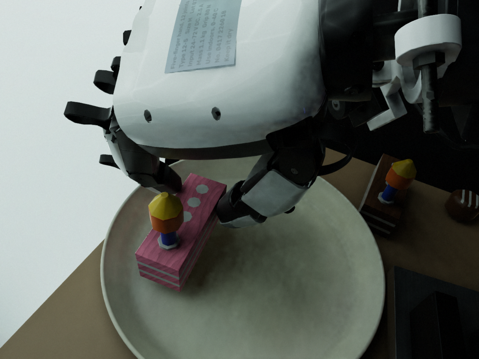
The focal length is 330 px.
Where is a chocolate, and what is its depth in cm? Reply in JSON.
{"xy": [467, 206], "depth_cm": 30.0}
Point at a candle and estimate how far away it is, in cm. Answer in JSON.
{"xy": [166, 211], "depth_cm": 17.9}
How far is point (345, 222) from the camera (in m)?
0.277
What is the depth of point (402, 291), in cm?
24.1
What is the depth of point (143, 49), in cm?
14.2
